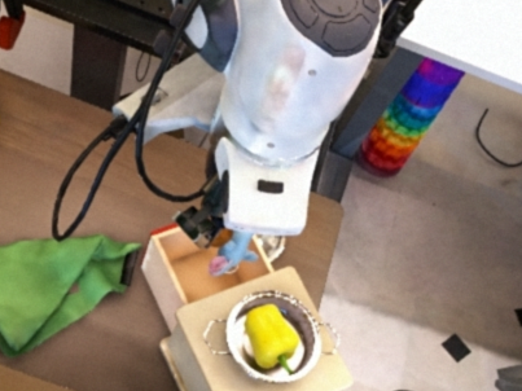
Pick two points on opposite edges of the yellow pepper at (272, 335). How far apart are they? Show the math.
Real size ≈ 6.7 cm
Endpoints: (262, 307), (284, 368)
Apparent size = √((284 - 262)² + (368 - 307)²) = 65 px
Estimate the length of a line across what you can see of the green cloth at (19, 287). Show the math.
Real size ≈ 12.8 cm
Endpoints: (12, 243), (29, 349)
Apparent size = √((29 - 12)² + (349 - 243)²) = 107 px
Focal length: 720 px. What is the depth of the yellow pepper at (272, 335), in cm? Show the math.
Distance from the camera = focal length × real size / apparent size = 720 × 6.7 / 65 = 74.2 cm
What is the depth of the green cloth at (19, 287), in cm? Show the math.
Distance from the camera = focal length × real size / apparent size = 720 × 12.8 / 107 = 86.1 cm
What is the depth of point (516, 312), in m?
1.824
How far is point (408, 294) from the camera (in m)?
1.773
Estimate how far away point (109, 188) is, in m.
0.911
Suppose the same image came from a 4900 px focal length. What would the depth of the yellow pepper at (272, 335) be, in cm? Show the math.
Distance from the camera = focal length × real size / apparent size = 4900 × 6.7 / 65 = 505.1 cm
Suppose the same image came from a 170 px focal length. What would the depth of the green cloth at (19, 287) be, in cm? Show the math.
Distance from the camera = focal length × real size / apparent size = 170 × 12.8 / 107 = 20.3 cm
